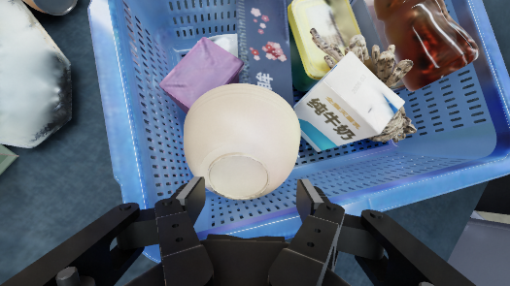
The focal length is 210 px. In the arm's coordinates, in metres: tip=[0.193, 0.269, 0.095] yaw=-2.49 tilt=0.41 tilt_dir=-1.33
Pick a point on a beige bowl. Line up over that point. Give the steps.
Beige bowl: pixel (244, 118)
Going straight down, the gripper lands at: (245, 188)
Gap right in the image ≈ -0.006 m
Gap up in the image ≈ 0.053 m
Image right, in the arm's axes = (cos(yaw), sin(yaw)) = (cos(-2.49), sin(-2.49)) = (-0.795, -0.606)
Image up, in the arm's axes = (-sin(yaw), cos(yaw)) = (0.606, -0.795)
Move = gap right × image right + gap up × image up = -0.006 × (-0.795, -0.606) + 0.053 × (0.606, -0.795) = (0.037, -0.038) m
New position = tip + move = (0.193, 0.269) + (0.037, -0.038) = (0.230, 0.231) m
Length of the move = √(0.037² + (-0.038)²) = 0.053 m
Already lined up (within 0.02 m)? 0.053 ≥ 0.02, so no
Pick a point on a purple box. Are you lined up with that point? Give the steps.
Purple box: pixel (202, 65)
Going straight down, the gripper lands at: (245, 188)
Gap right in the image ≈ -0.042 m
Gap up in the image ≈ 0.114 m
Image right, in the arm's axes = (cos(yaw), sin(yaw)) = (cos(-2.49), sin(-2.49)) = (-0.795, -0.606)
Image up, in the arm's axes = (-sin(yaw), cos(yaw)) = (0.606, -0.795)
Move = gap right × image right + gap up × image up = -0.042 × (-0.795, -0.606) + 0.114 × (0.606, -0.795) = (0.102, -0.065) m
New position = tip + move = (0.193, 0.269) + (0.102, -0.065) = (0.295, 0.204) m
Length of the move = √(0.102² + (-0.065)²) = 0.121 m
Lined up (within 0.02 m)? 0.121 ≥ 0.02, so no
